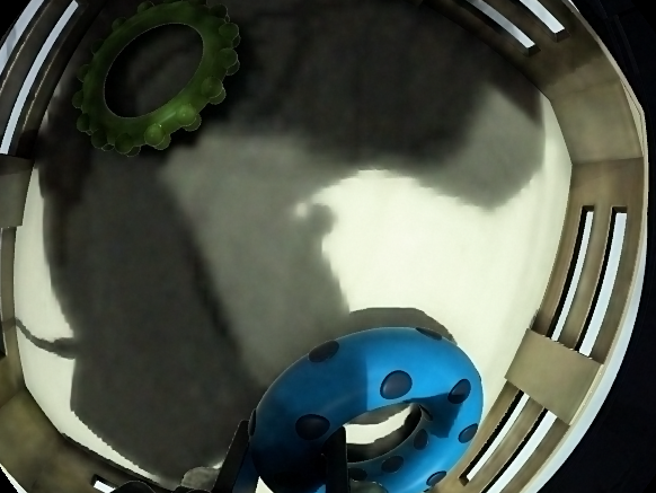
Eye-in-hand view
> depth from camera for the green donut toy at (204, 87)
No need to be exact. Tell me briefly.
The green donut toy at (204, 87) sits about 3 inches away.
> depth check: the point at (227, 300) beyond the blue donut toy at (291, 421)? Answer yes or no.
yes
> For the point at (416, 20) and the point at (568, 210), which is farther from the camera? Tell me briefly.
The point at (568, 210).
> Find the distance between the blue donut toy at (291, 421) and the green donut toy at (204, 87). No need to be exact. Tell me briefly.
4 inches or so.
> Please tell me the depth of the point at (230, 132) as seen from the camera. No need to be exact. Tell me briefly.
Around 3 inches.
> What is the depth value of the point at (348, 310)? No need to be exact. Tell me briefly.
Close to 4 inches.
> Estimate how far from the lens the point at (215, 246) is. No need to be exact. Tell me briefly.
Roughly 3 inches from the viewpoint.
